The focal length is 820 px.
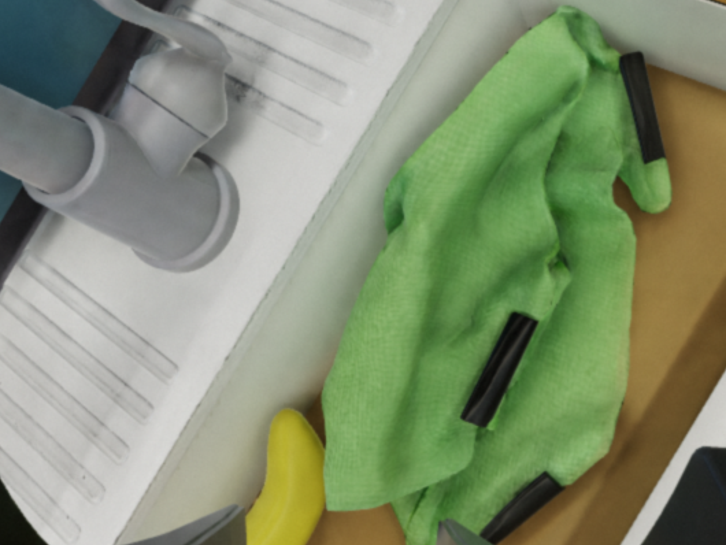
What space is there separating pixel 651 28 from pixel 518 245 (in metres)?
0.102

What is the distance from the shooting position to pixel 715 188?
1.109 ft

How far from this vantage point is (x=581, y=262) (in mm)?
353

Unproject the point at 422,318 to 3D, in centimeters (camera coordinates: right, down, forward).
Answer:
(2.4, 1.8, 33.1)

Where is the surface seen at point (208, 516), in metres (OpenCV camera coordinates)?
(-0.026, 0.041, 0.138)

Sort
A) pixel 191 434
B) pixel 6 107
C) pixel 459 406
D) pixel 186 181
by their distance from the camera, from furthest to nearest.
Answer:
pixel 459 406, pixel 191 434, pixel 186 181, pixel 6 107

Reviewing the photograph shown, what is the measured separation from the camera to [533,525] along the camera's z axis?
1.117 ft

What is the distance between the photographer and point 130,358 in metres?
0.327

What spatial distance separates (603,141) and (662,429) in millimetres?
120

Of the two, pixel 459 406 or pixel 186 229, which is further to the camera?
pixel 459 406

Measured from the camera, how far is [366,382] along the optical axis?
13.06 inches

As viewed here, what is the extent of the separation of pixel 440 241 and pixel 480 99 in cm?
6.5

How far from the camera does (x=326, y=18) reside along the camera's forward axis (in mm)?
325

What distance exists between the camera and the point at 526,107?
0.350m

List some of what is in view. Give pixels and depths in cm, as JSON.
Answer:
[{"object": "tap lever", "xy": [177, 70], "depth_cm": 27.2}, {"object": "green towel", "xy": [485, 408], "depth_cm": 33.6}]

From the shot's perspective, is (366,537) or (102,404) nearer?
(102,404)

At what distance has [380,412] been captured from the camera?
12.86 inches
